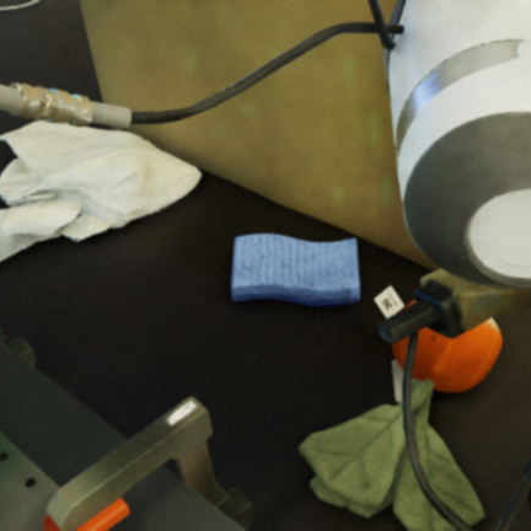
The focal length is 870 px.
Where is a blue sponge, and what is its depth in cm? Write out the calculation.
Pixel: (337, 262)
Edge pixels: (232, 266), (358, 273)
Apparent size = sqrt((358 - 232)**2 + (273 - 266)**2) = 126 px
Actual size ~ 11.0 cm
Depth = focal length * actual size / apparent size = 870 * 11.0 / 126 = 76.0 cm
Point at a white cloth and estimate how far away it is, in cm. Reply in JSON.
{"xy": [112, 172], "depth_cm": 82.5}
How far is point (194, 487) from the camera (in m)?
0.496
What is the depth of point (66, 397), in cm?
52.8
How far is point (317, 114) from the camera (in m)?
0.757
